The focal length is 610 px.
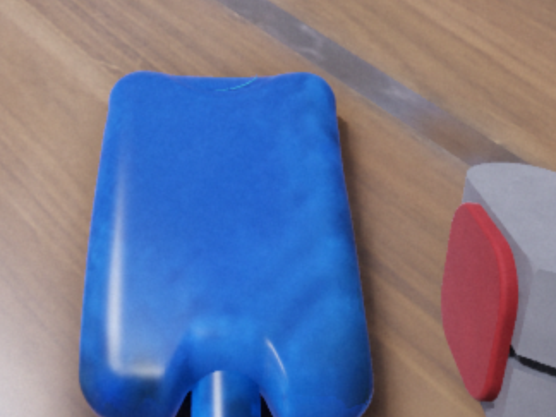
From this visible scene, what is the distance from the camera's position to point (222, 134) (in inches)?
8.39

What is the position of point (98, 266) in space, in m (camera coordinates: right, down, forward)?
(-0.056, 0.018, 0.185)

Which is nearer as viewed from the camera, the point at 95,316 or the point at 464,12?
the point at 95,316

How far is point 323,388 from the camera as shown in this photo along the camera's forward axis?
17.5 cm

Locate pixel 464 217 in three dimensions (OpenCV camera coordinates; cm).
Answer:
(3.4, 0.1, 12.1)

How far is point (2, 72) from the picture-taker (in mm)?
251

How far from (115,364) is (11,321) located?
53 millimetres

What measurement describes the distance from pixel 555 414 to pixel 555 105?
0.668ft

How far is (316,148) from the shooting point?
0.22m

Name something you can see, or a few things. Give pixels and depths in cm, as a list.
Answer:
- blue ice pack [210, 181]: 20.2 cm

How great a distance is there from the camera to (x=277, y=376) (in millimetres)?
174

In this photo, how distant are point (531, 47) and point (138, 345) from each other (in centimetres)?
22.8

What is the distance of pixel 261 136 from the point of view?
215mm

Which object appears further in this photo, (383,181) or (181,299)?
(383,181)

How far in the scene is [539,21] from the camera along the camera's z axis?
0.30 metres

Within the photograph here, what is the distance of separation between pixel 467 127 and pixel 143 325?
0.16 m

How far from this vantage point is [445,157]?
0.26 m
